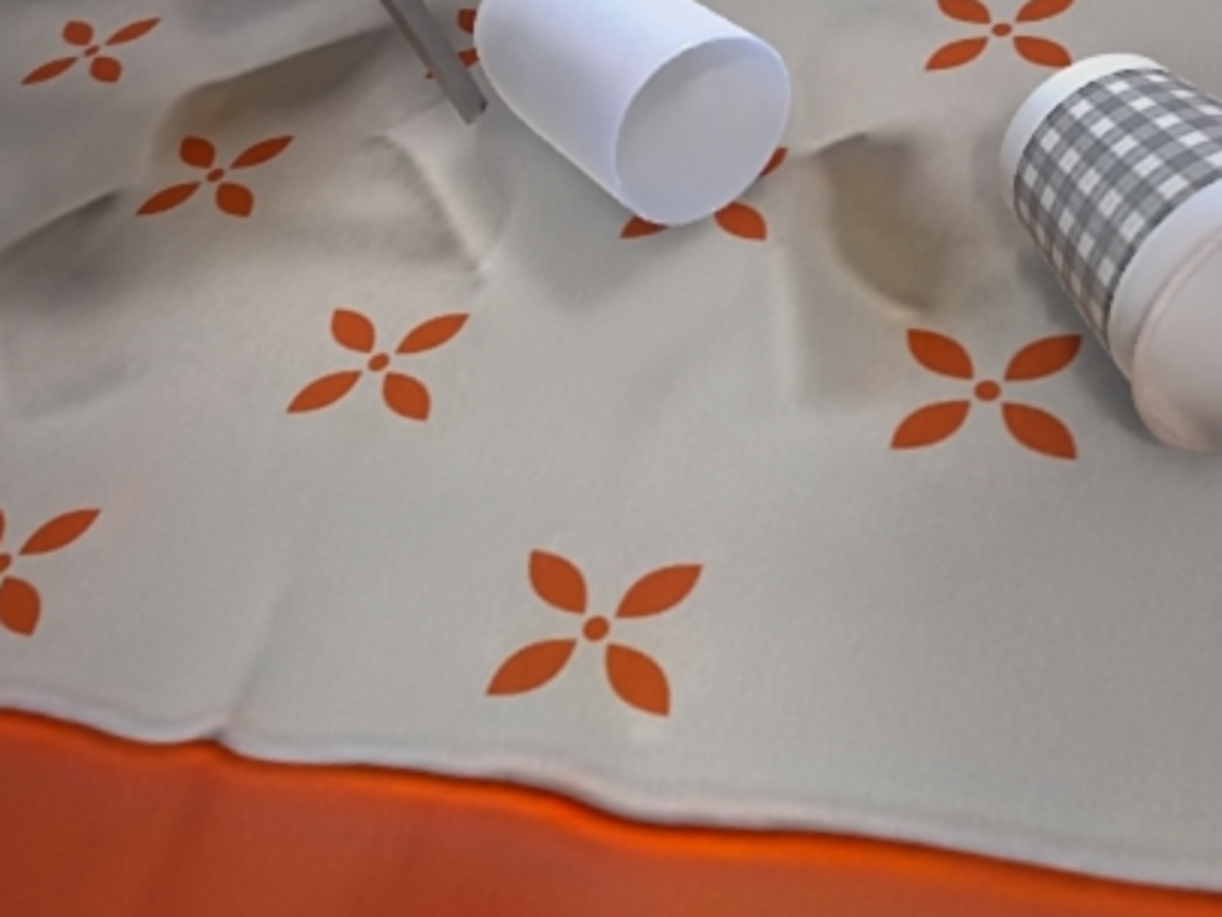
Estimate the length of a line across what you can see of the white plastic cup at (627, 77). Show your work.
Physical size ≈ 5.9 cm
Edges: (564, 154), (692, 0)
Size in pixels = sqrt((692 - 564)^2 + (154 - 0)^2) = 200 px
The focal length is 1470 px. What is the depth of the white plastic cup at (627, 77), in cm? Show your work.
Distance from the camera = focal length * physical size / size in pixels = 1470 * 5.9 / 200 = 43.4 cm
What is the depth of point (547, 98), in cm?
43.4
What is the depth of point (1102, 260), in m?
0.339
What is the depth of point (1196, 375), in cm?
36.8
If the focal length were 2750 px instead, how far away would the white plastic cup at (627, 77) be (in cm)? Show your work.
Distance from the camera = focal length * physical size / size in pixels = 2750 * 5.9 / 200 = 81.1 cm
